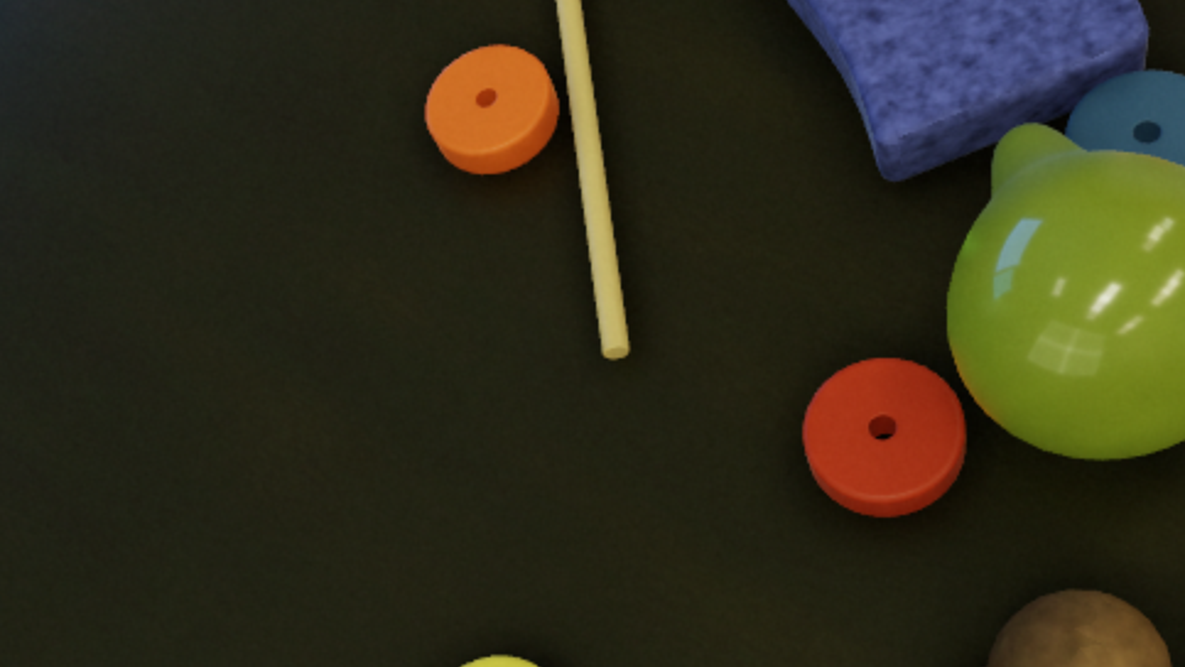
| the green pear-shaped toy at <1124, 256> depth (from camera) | 10.2 inches. |
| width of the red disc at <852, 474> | 1.3 inches. |
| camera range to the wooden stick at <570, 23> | 15.1 inches. |
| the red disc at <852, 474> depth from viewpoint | 12.1 inches. |
